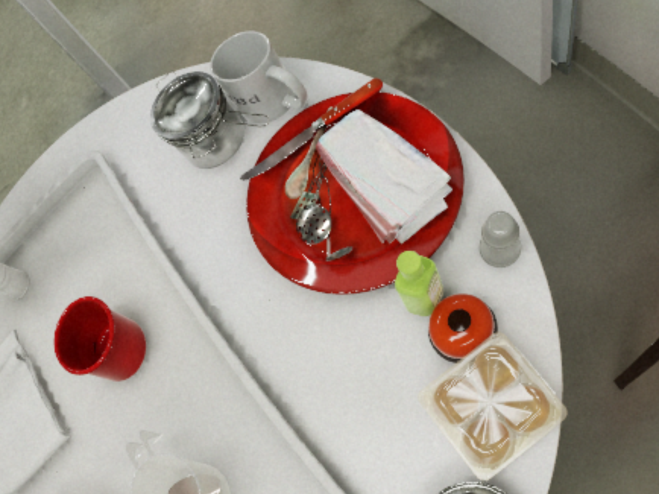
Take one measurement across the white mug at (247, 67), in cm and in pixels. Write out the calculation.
Actual span ~ 12.4 cm
Endpoints: (226, 39), (283, 114)
Apparent span = sqrt((283 - 226)**2 + (114 - 39)**2) = 94 px
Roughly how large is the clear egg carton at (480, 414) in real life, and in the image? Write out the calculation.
Actual span ~ 10.7 cm
Endpoints: (448, 440), (537, 370)
Apparent span = sqrt((537 - 448)**2 + (440 - 370)**2) = 113 px
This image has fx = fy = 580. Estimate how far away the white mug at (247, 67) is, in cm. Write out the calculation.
Depth = focal length * actual span / apparent span = 580 * 12.4 / 94 = 76.5 cm
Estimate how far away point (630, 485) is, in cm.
109.5
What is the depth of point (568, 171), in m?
1.415
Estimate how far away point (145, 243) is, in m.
0.722
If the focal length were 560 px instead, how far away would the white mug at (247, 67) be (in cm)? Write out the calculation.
Depth = focal length * actual span / apparent span = 560 * 12.4 / 94 = 73.9 cm
